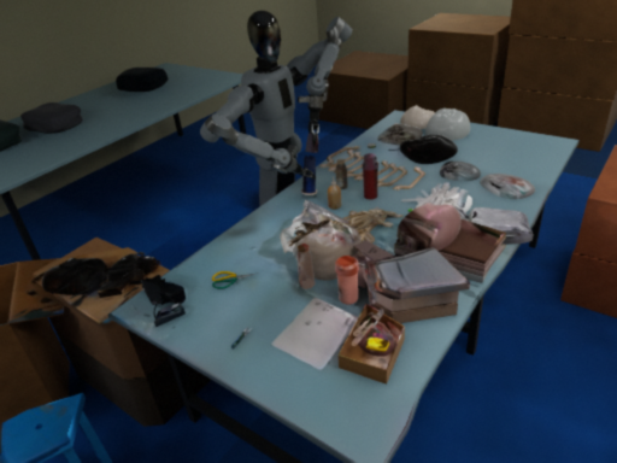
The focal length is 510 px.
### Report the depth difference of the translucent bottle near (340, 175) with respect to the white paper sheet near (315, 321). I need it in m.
0.78 meters

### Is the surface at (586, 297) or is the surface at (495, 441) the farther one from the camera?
The surface at (586, 297)

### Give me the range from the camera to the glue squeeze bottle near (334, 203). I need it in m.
2.60 meters

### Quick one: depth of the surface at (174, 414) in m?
2.54 meters

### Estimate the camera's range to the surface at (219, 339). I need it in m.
1.93 meters

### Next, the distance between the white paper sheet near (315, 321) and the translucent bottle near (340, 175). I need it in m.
1.03 meters

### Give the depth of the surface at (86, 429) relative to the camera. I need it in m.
2.18 meters

